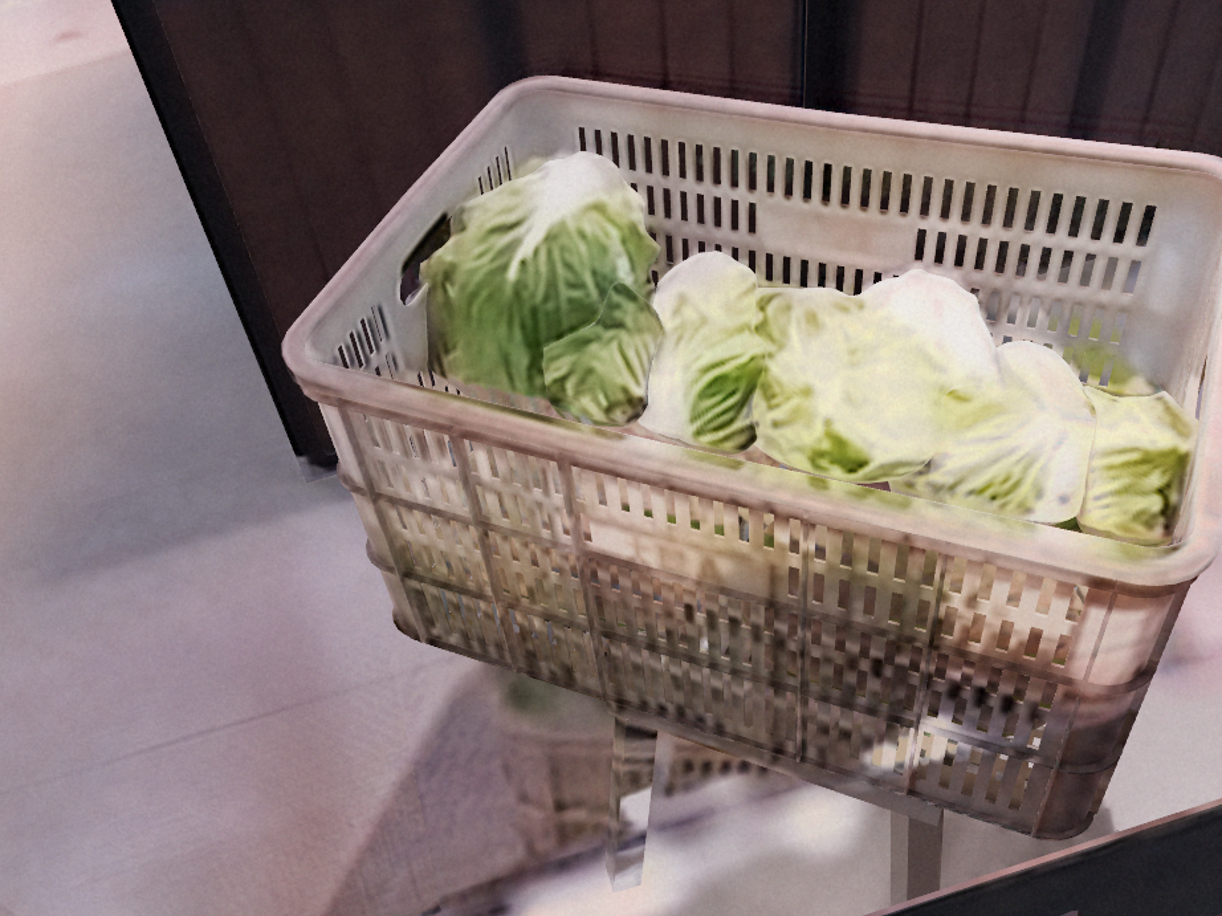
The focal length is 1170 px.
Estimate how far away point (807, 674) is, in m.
0.84
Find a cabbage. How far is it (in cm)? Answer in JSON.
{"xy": [893, 369], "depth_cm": 83.6}
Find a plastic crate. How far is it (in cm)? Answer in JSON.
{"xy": [1164, 349], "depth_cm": 96.3}
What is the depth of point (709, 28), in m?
1.40
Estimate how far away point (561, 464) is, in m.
0.78
